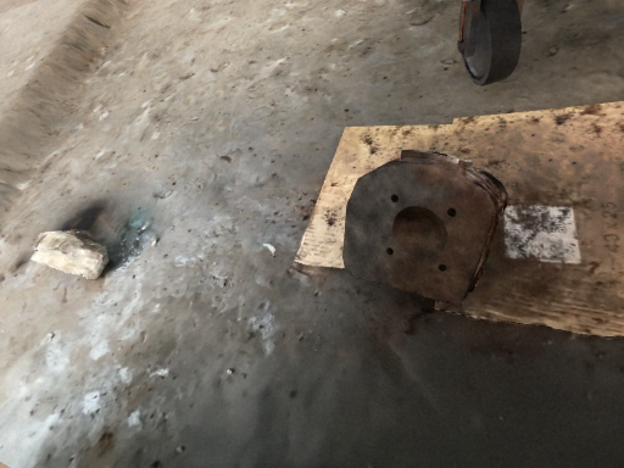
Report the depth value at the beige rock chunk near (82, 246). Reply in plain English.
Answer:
The camera is separated from the beige rock chunk near (82, 246) by 69.2cm.
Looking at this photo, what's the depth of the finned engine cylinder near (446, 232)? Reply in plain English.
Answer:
The finned engine cylinder near (446, 232) lies at roughly 40.0cm from the camera.
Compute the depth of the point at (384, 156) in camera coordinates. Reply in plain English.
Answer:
Judging by eye, the point at (384, 156) is 63.2cm from the camera.
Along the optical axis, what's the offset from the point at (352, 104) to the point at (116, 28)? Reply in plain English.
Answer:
Along the viewing axis, the point at (116, 28) lies beyond the point at (352, 104) by 59.0cm.
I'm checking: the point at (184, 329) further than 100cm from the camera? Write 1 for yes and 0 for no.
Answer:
0
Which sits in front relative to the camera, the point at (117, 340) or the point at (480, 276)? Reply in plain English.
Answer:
Of the point at (480, 276) and the point at (117, 340), the one nearer the lens is the point at (480, 276).
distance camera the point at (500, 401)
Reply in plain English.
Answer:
The point at (500, 401) lies at roughly 41.1cm from the camera.
